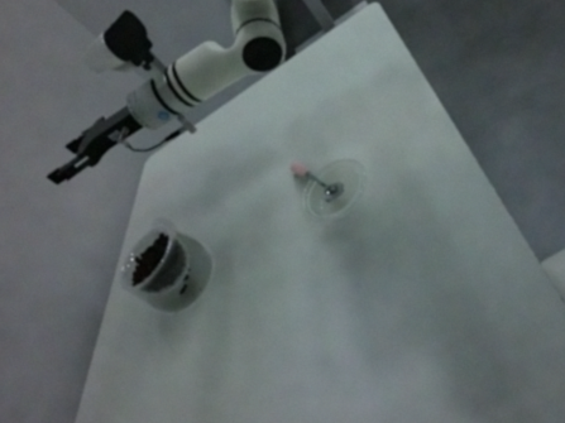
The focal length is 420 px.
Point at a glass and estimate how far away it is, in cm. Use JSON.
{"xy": [185, 267], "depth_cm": 52.2}
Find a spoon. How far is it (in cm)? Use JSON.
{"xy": [330, 191], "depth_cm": 49.0}
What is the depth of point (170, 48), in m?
1.36
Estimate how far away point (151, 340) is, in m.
0.56
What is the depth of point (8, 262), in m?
0.60
